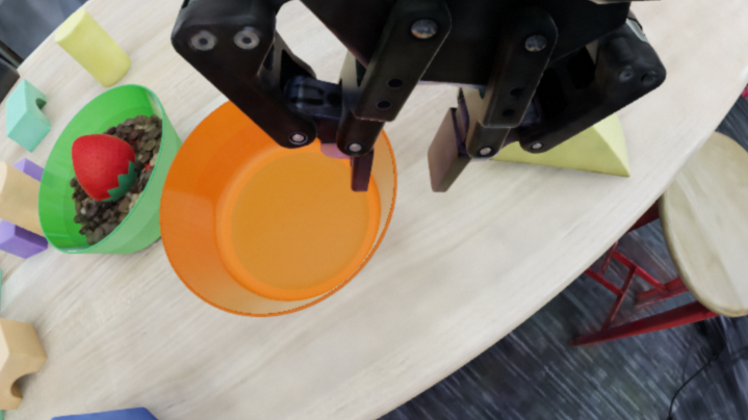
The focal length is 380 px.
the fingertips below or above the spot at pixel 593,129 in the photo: below
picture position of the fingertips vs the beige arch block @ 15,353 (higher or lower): higher
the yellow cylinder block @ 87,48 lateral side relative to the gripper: left
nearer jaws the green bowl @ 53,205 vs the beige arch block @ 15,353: the green bowl
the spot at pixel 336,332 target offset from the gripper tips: left 2.6 centimetres, then down 6.8 centimetres, then forward 4.8 centimetres
